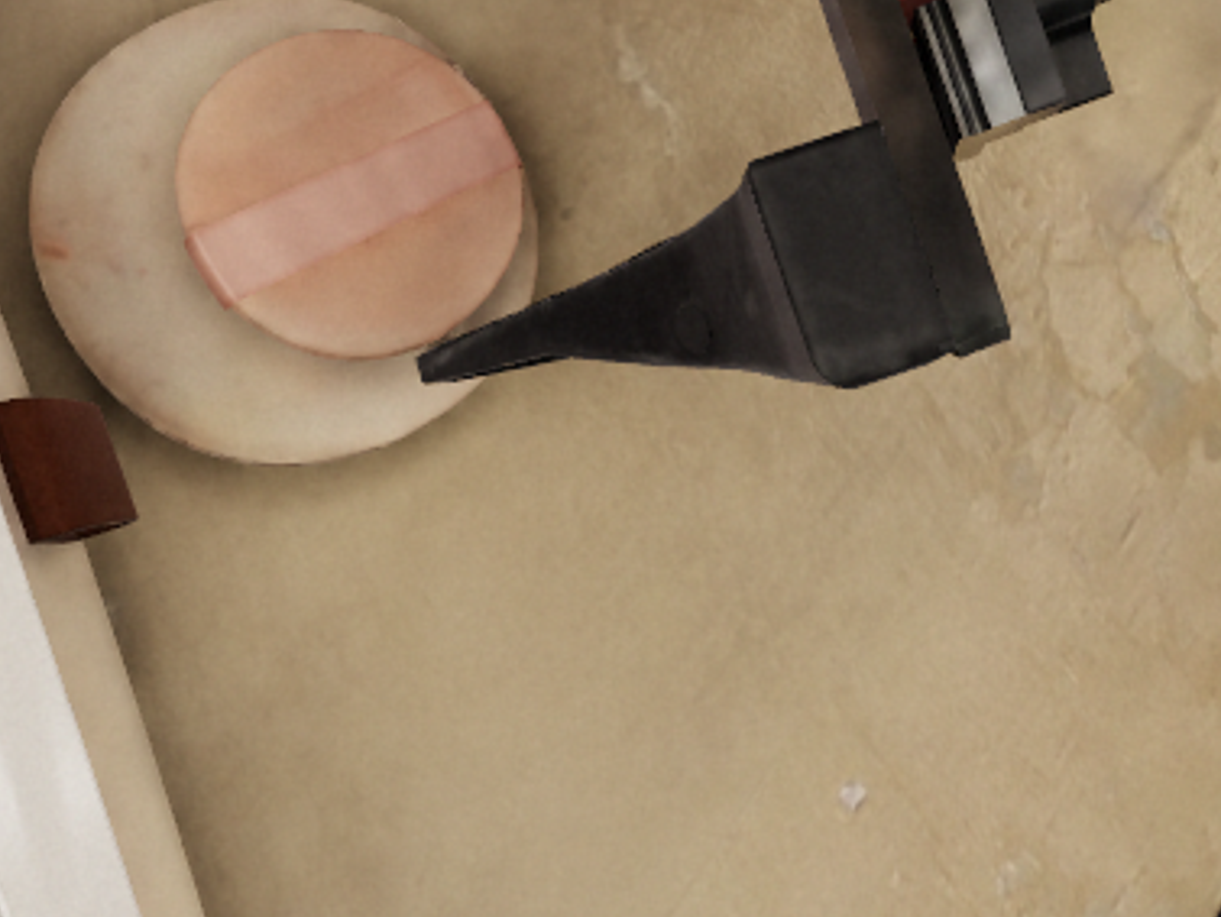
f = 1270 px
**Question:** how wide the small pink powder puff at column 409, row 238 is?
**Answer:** Probably around 6.0 centimeters.

